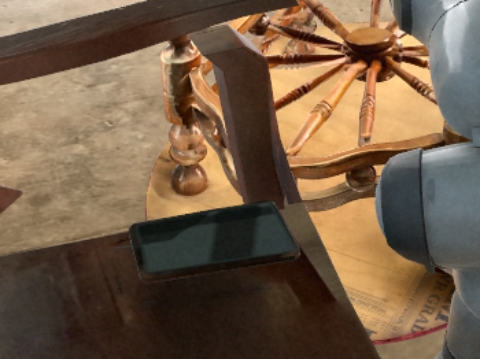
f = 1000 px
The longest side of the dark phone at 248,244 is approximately 7 inches.
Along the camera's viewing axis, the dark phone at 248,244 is 42 inches out.
